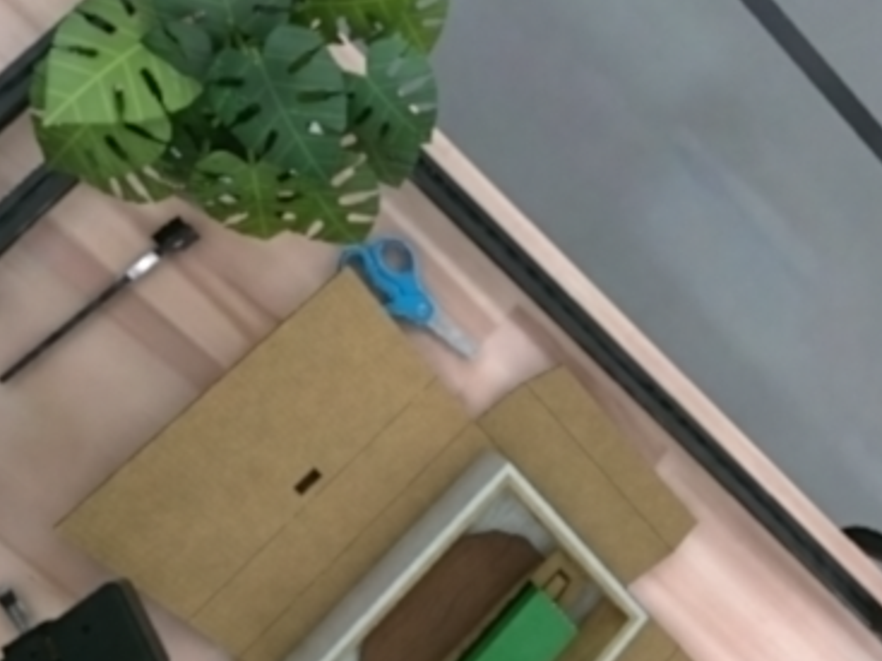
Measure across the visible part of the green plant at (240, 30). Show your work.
Physical size ≈ 18.0 cm
Edges: (62, 19), (434, 44)
Size in pixels = √((434 - 62)² + (44 - 19)²) = 373 px
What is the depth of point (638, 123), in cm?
148.9
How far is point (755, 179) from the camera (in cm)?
155.9
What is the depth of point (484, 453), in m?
0.496
